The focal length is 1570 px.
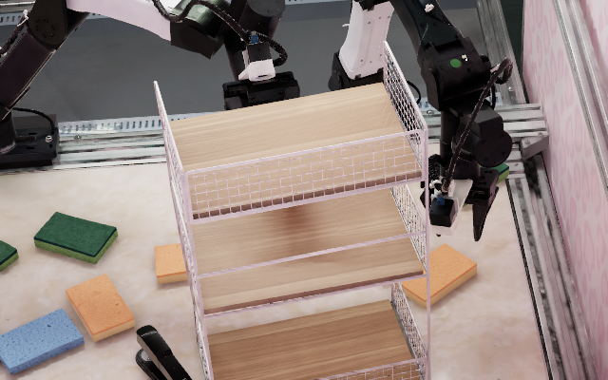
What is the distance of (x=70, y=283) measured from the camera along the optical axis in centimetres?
241.7

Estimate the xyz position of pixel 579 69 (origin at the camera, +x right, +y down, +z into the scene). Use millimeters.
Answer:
(367, -160, 2090)

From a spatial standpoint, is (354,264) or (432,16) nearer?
(354,264)

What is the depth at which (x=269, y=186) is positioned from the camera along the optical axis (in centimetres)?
191.8

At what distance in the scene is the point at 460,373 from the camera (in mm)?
2224

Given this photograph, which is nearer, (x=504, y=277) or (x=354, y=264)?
(x=354, y=264)

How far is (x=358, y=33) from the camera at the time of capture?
7.986ft

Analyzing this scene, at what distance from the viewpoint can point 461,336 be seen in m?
2.280

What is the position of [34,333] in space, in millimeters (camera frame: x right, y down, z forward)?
(-397, 212, 2315)

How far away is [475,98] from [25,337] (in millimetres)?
746

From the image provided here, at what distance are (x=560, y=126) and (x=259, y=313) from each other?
1.932 ft

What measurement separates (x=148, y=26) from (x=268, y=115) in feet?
1.150

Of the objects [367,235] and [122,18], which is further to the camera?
[122,18]

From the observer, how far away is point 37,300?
7.847ft

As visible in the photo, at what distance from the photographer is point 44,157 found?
2632 millimetres

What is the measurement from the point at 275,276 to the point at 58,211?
63.9 cm

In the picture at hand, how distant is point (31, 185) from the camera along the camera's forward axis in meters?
2.608

